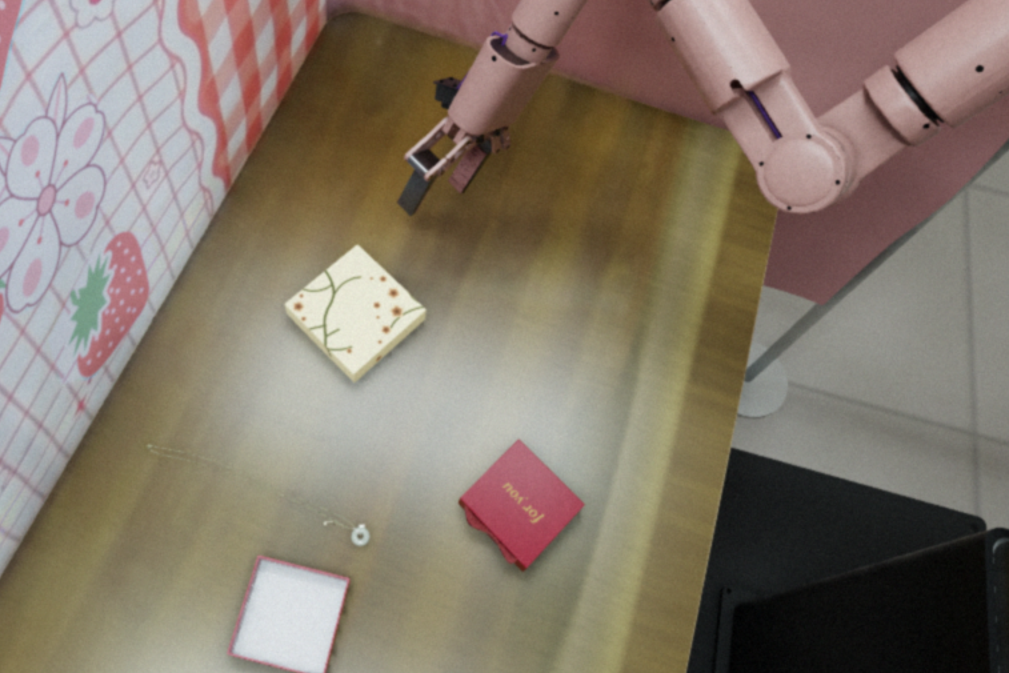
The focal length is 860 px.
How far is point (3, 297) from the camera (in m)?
0.60
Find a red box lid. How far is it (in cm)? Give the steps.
Location: (525, 517)
Endpoints: (485, 472), (552, 539)
Apparent size = √((552 - 485)² + (539 - 472)²) = 95 px
True size ≈ 8.5 cm
Distance = focal length · true size / apparent size = 860 · 8.5 / 95 = 76.9 cm
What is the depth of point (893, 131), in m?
0.67
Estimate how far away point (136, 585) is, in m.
0.77
